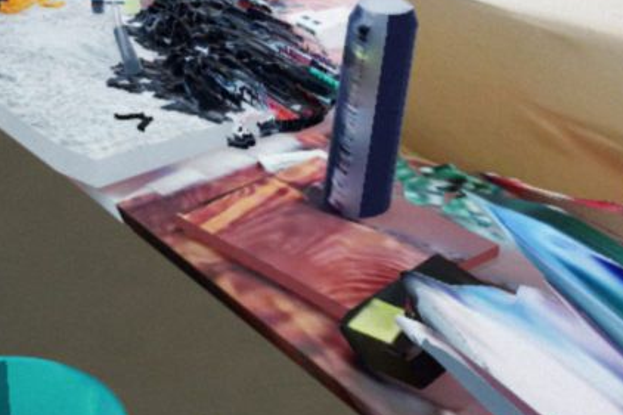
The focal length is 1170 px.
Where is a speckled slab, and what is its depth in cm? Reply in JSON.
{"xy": [61, 101], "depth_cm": 147.8}
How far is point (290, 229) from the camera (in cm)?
129.7
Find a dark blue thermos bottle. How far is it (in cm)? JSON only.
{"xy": [363, 175], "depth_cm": 130.0}
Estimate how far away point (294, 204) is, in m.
1.345
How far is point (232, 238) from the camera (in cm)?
127.2
